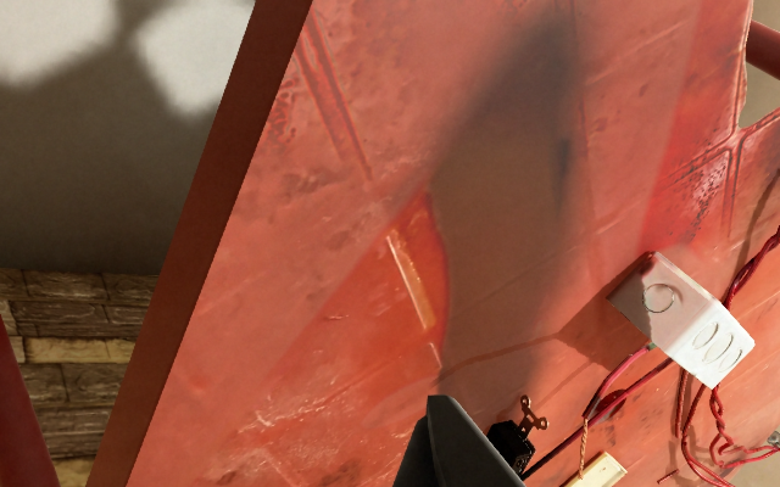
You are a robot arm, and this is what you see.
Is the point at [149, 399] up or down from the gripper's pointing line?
down
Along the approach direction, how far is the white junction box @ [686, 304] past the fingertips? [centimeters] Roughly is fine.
approx. 33 centimeters
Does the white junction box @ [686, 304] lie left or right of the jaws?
right
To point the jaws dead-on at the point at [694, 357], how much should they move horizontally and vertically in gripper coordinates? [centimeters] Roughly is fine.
right: 20 centimeters, down: 23 centimeters
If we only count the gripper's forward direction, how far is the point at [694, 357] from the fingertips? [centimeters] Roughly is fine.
approx. 33 centimeters
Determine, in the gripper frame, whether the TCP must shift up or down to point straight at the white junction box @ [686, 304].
down
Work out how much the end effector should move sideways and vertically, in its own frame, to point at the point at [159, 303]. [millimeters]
left: 120 millimeters, down: 130 millimeters
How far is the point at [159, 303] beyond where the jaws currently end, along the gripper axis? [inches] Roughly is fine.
approx. 10 inches
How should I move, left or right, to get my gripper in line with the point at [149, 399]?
left
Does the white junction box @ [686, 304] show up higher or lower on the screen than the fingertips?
higher
